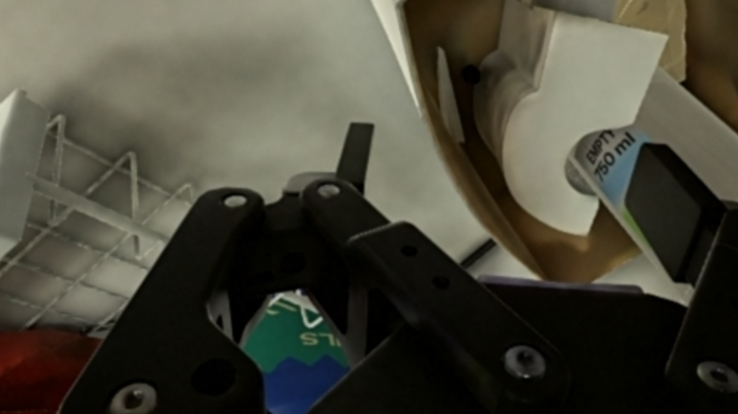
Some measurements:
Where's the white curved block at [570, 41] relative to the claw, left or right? right
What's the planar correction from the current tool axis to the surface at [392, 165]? 4.2 cm left / 13.6 cm down
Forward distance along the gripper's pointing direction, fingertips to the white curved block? 13.2 cm
